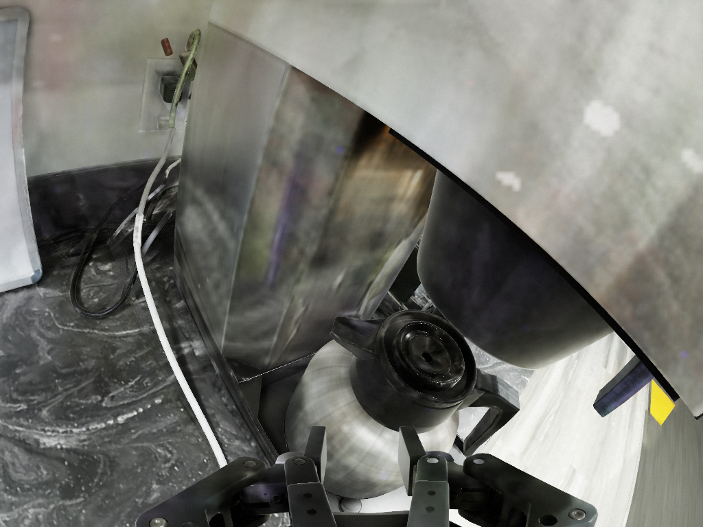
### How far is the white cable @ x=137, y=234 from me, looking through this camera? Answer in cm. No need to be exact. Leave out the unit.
38

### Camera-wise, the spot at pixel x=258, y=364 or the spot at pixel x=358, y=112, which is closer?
spot at pixel x=358, y=112

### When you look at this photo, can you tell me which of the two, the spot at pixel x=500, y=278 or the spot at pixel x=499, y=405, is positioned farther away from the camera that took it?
spot at pixel x=499, y=405

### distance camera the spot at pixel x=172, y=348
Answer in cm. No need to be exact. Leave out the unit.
37

